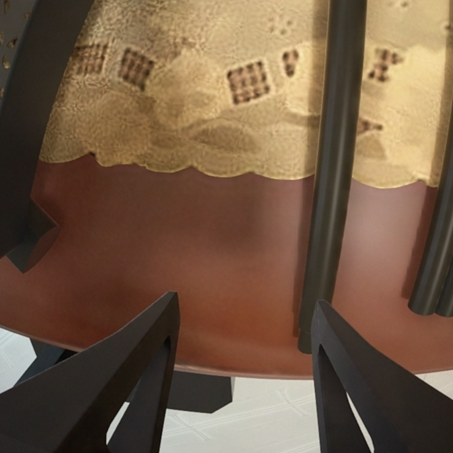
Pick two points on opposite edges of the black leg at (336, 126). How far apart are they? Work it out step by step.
True span ≈ 1.7 cm
Edges: (319, 125), (357, 129)
Apparent span = √((357 − 319)² + (129 − 125)²) = 38 px
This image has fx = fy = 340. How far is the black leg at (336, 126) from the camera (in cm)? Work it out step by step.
Depth = focal length × true span ÷ apparent span = 340 × 1.7 ÷ 38 = 15.2 cm
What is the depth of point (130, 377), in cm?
6.1
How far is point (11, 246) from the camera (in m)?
0.130
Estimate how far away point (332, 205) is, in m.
0.146
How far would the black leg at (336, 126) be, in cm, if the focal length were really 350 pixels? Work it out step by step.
Depth = focal length × true span ÷ apparent span = 350 × 1.7 ÷ 38 = 15.7 cm
